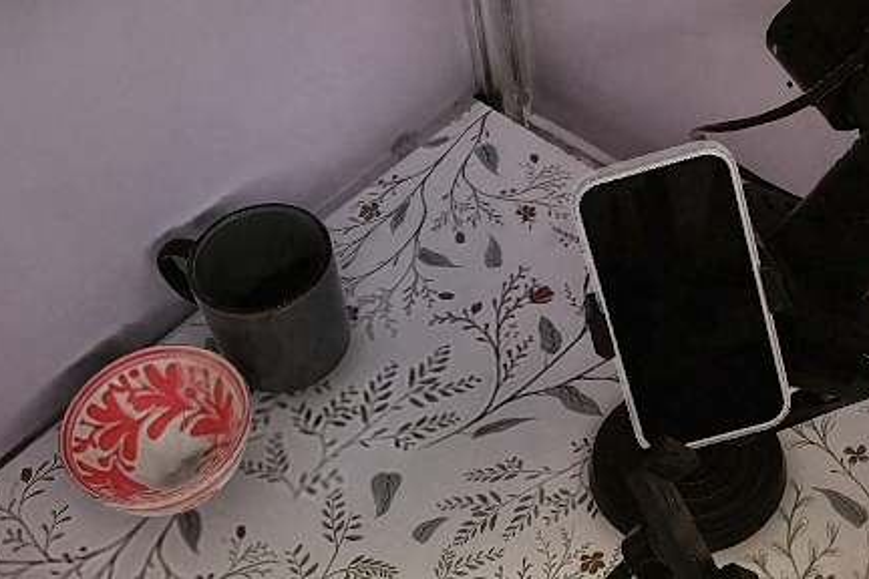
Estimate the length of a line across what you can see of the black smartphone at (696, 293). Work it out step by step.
Physical size: about 7.3 cm
Opposite edges: (605, 318), (760, 277)
Size in the image = sqrt((760 - 605)^2 + (318 - 277)^2) = 160 px
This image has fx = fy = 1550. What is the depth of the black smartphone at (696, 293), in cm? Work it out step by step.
Distance from the camera = focal length * physical size / size in the image = 1550 * 7.3 / 160 = 70.7 cm
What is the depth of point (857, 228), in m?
0.747
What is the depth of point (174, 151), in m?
0.988
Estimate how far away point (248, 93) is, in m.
1.010
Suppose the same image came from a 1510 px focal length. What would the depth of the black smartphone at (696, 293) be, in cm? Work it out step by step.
Distance from the camera = focal length * physical size / size in the image = 1510 * 7.3 / 160 = 68.9 cm
